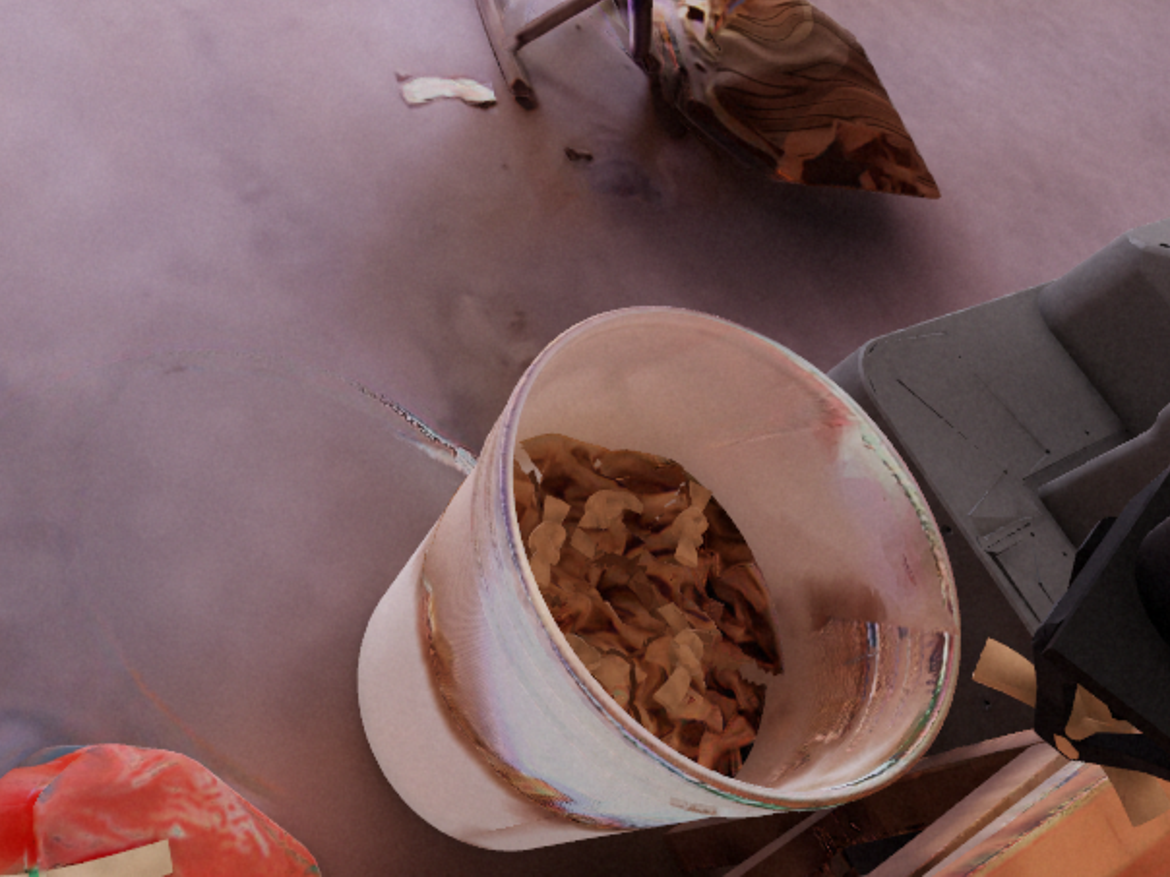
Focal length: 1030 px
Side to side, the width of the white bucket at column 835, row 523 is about 39.1 cm.
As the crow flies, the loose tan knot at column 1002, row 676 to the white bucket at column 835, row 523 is 34.6 cm.
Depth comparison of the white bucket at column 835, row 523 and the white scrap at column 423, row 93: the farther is the white scrap.
